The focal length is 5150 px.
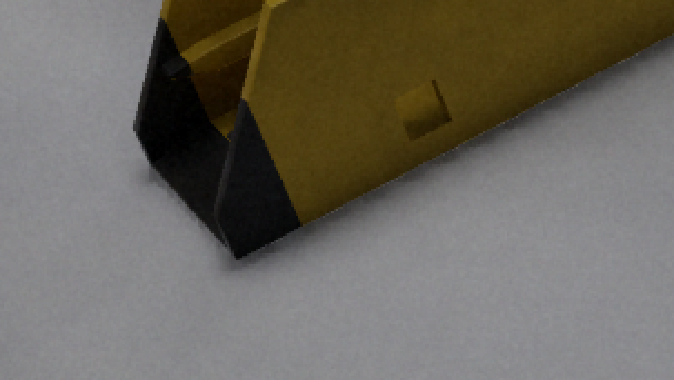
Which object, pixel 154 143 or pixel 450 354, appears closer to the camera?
pixel 450 354

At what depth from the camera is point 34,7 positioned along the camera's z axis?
23.62 inches

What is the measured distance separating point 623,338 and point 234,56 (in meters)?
0.081

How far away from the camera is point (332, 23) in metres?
0.513

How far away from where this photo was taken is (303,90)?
51.4 centimetres

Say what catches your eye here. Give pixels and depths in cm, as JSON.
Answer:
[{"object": "yellow casing", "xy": [334, 34], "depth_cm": 51.3}]

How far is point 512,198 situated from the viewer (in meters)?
0.507

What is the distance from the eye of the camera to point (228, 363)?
50.0 cm

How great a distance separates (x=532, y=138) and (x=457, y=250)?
2.1 cm

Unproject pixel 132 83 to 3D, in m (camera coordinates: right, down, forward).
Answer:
(-0.023, -0.012, 0.569)

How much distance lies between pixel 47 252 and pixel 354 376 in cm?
6.2

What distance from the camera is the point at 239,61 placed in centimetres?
54.3

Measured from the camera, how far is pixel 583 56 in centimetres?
52.3

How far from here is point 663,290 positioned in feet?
1.570

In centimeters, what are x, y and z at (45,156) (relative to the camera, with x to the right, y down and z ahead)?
(-3.2, -0.4, 56.1)

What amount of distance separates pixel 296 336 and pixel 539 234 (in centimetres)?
2.5
